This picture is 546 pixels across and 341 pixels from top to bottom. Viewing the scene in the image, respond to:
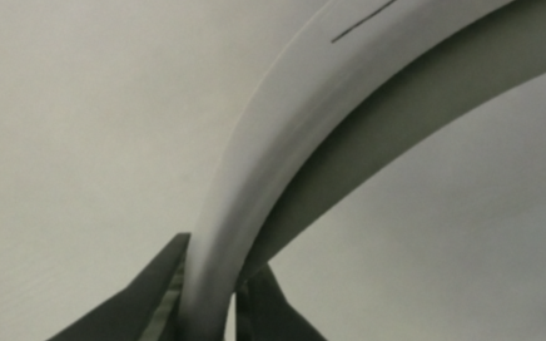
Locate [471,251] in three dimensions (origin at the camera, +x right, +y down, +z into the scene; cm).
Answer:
(8.1, 3.3, 28.3)

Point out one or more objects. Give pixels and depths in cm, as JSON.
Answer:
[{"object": "light grey headphones", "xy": [415, 45], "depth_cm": 8.8}]

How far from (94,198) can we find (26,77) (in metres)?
0.06

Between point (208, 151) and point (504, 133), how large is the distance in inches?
4.44

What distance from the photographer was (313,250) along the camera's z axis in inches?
11.57

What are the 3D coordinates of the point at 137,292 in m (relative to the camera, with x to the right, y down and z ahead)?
(-0.022, 0.019, 0.107)

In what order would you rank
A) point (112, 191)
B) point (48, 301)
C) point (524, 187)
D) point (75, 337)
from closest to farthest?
point (75, 337), point (524, 187), point (112, 191), point (48, 301)

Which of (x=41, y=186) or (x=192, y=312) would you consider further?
(x=41, y=186)

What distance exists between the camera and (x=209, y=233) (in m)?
0.10

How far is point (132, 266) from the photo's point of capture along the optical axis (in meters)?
0.31

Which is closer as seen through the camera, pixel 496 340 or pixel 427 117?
pixel 427 117

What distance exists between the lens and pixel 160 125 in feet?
0.88

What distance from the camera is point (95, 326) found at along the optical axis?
0.304 feet

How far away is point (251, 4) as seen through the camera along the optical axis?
23.7 cm

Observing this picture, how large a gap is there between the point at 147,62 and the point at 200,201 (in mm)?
66

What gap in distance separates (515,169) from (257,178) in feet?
0.62

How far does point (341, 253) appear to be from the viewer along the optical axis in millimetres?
293

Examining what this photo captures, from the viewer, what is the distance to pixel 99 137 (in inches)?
10.89
